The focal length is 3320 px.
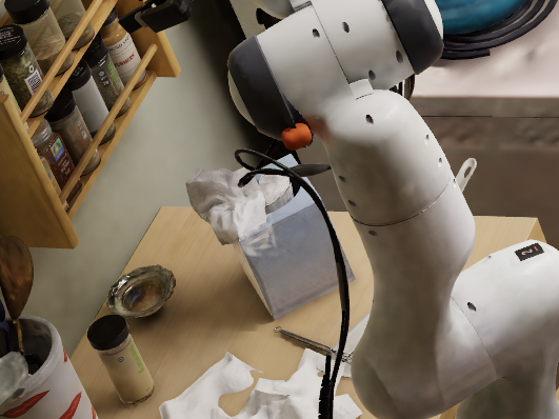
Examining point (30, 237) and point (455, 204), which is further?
point (30, 237)

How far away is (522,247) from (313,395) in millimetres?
566

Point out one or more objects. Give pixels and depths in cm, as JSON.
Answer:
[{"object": "wooden spoon", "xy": [7, 270], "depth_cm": 385.5}, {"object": "round dish", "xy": [160, 284], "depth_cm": 410.9}]

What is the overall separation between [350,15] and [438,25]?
90 millimetres

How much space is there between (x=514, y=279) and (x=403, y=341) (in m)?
0.132

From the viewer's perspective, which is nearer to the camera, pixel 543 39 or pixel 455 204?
pixel 455 204

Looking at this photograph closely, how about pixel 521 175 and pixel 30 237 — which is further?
pixel 521 175

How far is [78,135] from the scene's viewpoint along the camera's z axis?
396.9cm

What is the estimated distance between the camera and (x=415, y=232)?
3.232m

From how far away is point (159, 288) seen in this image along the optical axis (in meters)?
4.115

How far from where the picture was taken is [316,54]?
10.565 ft

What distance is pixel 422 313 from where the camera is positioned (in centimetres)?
328.1

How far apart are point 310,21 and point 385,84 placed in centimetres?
9.7

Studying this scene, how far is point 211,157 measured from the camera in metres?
4.380

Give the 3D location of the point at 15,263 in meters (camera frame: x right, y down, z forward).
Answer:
(-0.306, 0.063, 3.845)

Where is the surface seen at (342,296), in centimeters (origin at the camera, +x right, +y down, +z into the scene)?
(6.2, 8.5, 324.9)

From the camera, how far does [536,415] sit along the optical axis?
338.7 centimetres

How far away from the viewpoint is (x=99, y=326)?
3.934 metres
